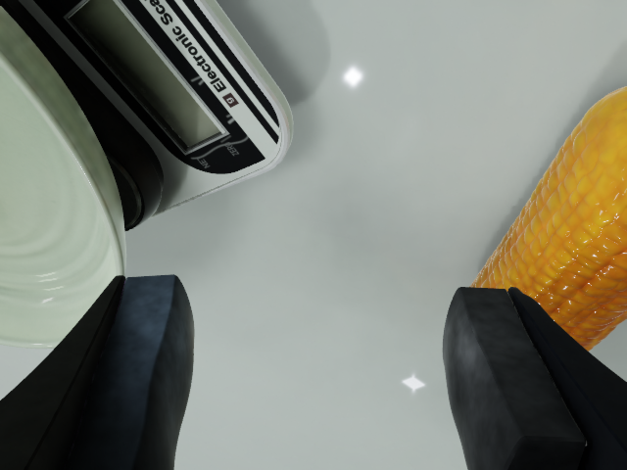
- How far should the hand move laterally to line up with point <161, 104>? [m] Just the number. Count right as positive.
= -0.050
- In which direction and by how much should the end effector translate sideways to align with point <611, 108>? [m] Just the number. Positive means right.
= 0.073
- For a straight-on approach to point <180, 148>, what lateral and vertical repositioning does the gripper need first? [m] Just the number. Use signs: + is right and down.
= -0.046, -0.001
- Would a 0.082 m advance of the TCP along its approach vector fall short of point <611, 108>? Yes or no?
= no
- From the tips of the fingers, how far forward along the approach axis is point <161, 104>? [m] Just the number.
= 0.088
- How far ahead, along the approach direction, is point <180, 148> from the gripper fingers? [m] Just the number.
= 0.087
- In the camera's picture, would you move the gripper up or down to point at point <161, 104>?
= up
